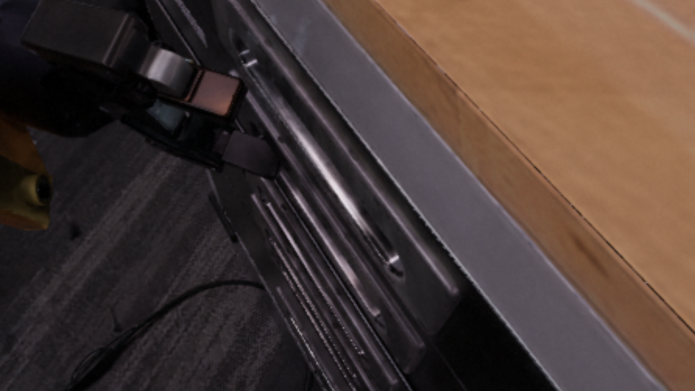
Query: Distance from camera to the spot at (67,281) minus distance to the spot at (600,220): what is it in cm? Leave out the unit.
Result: 89.0
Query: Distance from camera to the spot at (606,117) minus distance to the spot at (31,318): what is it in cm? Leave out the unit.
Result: -83.8
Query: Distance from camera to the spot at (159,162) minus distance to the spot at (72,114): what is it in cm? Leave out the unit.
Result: 85.2
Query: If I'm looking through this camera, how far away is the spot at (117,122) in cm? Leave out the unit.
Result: 119.7
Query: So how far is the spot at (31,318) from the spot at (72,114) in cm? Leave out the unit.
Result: 84.9
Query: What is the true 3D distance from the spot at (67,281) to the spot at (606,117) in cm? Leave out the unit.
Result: 108.3
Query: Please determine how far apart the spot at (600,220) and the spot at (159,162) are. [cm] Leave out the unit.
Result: 113.6
